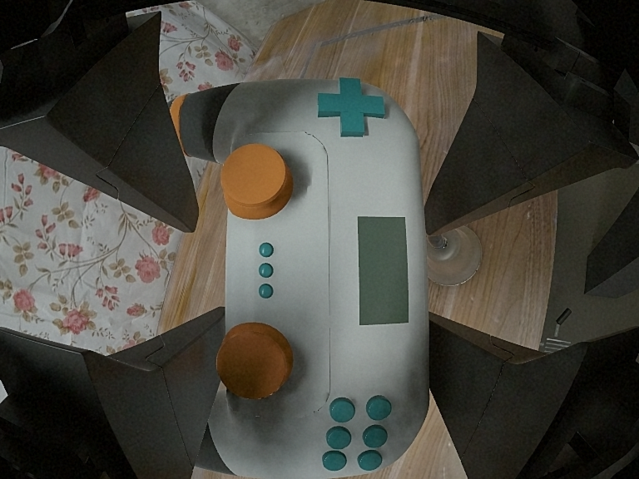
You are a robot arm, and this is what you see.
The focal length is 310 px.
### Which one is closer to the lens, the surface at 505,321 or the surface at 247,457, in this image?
The surface at 247,457

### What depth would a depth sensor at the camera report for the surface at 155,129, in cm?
7.5 centimetres

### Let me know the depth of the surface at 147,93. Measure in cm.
6.9 centimetres

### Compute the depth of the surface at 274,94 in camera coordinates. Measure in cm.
9.6 centimetres

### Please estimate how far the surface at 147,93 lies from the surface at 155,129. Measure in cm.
1.1 centimetres

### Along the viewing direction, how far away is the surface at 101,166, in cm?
5.4 centimetres

